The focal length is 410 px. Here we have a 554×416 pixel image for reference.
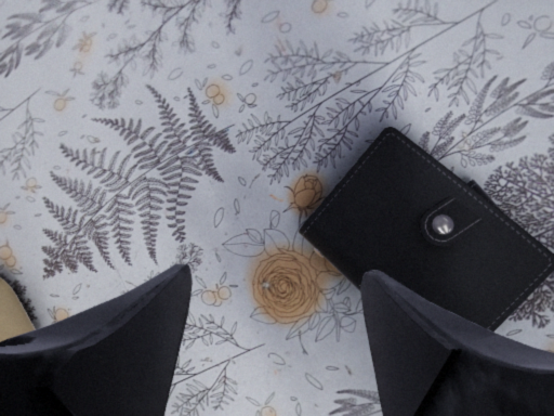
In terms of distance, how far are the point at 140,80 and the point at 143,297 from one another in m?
0.19

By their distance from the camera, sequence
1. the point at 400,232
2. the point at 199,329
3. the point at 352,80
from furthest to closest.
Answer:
the point at 199,329, the point at 352,80, the point at 400,232

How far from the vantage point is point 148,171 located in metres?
0.26

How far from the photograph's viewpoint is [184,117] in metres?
0.26

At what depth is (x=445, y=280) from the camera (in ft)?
0.68

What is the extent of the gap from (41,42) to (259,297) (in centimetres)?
22.1

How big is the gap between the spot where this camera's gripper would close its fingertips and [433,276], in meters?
0.10

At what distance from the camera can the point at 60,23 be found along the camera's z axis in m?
0.27

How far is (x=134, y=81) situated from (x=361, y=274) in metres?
0.18

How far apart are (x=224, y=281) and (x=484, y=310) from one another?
143 millimetres

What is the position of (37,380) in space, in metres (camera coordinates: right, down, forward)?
(-0.036, 0.026, 0.062)

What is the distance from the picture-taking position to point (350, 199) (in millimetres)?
216

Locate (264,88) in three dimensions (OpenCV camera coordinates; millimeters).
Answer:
(-7, -71, 245)

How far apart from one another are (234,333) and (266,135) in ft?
0.40

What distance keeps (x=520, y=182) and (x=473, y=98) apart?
5.1 cm

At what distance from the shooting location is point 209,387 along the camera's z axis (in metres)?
0.26

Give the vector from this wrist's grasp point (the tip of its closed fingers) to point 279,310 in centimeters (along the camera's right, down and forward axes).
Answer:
(0.2, 4.2, 10.2)

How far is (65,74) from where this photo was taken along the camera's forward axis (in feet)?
0.89

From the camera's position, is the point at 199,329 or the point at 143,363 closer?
the point at 143,363

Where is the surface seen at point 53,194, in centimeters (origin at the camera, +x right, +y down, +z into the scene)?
(-14.9, -0.9, 27.6)

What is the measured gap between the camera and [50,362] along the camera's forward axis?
0.214 feet

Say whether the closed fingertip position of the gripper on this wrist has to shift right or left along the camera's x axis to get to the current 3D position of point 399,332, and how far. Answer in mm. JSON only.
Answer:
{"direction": "right", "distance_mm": 32}

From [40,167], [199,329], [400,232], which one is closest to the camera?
[400,232]

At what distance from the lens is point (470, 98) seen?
22.1 centimetres

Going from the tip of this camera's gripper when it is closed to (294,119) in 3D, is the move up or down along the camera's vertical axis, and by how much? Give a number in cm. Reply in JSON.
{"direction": "up", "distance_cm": 7.0}

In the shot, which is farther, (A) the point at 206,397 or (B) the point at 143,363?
(A) the point at 206,397
